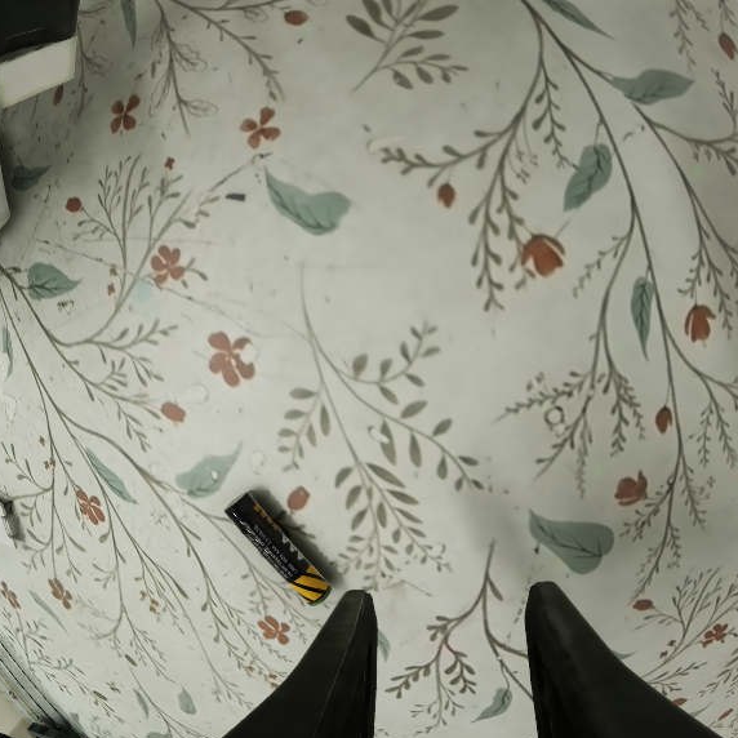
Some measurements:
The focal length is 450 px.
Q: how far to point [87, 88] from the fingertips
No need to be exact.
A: ~8 inches
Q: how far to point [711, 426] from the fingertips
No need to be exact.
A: ~4 inches
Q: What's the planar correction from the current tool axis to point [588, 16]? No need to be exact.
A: right by 2 inches, up by 6 inches
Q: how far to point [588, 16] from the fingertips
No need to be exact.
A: ~7 inches
